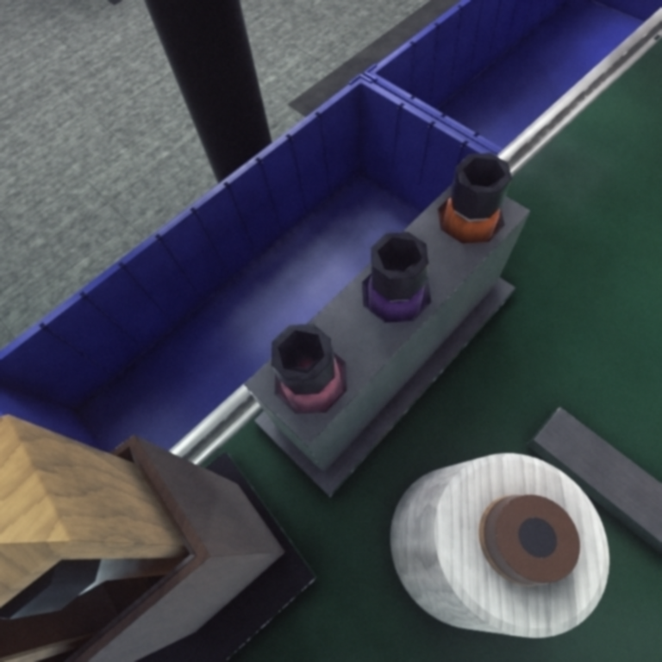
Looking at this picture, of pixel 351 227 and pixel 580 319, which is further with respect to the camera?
pixel 351 227

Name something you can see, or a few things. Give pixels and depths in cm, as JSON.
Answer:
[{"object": "white thread cone", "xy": [536, 552], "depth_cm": 13.6}]

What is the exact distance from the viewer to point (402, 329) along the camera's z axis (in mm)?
220

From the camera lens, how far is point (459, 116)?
0.64m

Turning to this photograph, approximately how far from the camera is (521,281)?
0.32 meters

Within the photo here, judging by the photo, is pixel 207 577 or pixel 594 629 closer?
pixel 207 577

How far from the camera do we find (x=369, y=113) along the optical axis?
530mm

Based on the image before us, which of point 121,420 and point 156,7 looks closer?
point 121,420

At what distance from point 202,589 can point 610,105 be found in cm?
44.7

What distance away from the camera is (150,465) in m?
0.15

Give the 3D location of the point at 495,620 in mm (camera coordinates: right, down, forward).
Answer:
(51, 89, 144)

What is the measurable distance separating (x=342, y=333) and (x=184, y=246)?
304 mm

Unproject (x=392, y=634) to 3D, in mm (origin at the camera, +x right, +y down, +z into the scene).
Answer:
(32, 157, 240)

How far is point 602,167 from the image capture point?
0.36 m

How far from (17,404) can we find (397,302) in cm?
37.1

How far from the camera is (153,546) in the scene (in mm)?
122

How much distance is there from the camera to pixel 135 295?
0.46 metres

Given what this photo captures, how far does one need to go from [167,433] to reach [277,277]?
8.33 inches
